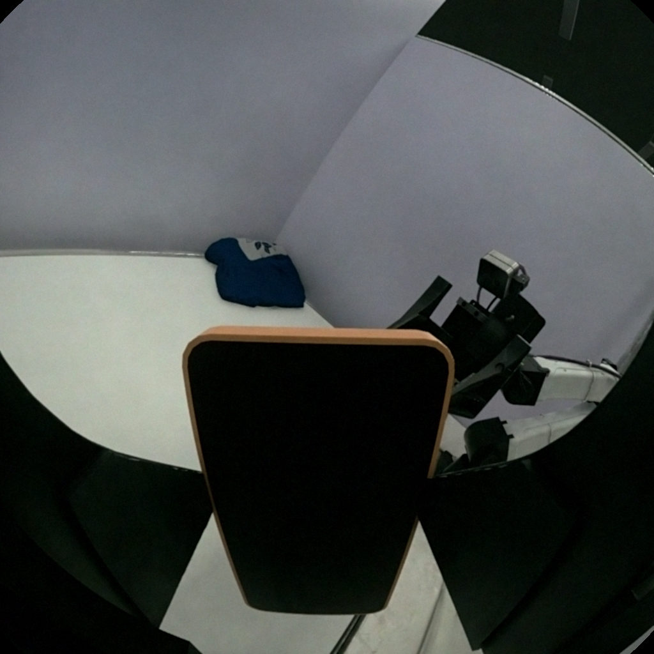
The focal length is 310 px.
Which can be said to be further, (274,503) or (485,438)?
(485,438)

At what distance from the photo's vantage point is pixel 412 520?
0.09 meters

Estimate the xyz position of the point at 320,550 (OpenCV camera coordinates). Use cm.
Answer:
(-0.2, 8.7, 9.8)

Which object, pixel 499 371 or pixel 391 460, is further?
pixel 499 371

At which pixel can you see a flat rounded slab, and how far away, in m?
(308, 521), 0.093 m

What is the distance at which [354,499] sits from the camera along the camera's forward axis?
9.0 centimetres

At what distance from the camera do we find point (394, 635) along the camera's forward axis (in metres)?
0.21

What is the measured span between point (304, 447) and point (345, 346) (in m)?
0.03

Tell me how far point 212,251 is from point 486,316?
637mm

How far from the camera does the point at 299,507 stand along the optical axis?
0.299ft

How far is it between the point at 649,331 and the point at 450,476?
0.06 meters

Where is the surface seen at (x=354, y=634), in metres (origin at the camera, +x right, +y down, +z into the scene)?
(0.029, 0.320, 0.204)

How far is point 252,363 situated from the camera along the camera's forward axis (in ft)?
0.26

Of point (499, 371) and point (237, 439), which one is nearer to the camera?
point (237, 439)

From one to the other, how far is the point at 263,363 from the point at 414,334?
4.1 centimetres

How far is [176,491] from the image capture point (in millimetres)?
69

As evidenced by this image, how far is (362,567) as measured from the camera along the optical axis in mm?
101

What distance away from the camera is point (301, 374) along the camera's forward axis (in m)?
0.08
